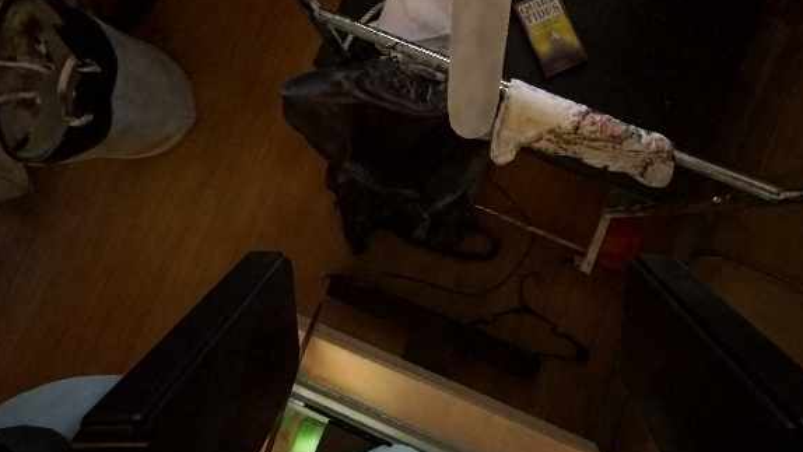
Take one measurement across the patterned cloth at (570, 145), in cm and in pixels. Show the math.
True span ≈ 26.3 cm
Edge pixels: (496, 117), (667, 183)
Span in the image = √((667 − 496)² + (183 − 117)²) = 183 px
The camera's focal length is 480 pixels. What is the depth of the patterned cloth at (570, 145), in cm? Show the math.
Distance from the camera = focal length × true span / span in the image = 480 × 26.3 / 183 = 69.0 cm
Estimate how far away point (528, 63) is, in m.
1.083
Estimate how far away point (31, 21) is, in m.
1.277
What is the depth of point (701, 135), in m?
1.053
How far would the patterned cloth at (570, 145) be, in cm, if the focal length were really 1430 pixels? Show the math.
Distance from the camera = focal length × true span / span in the image = 1430 × 26.3 / 183 = 205.5 cm
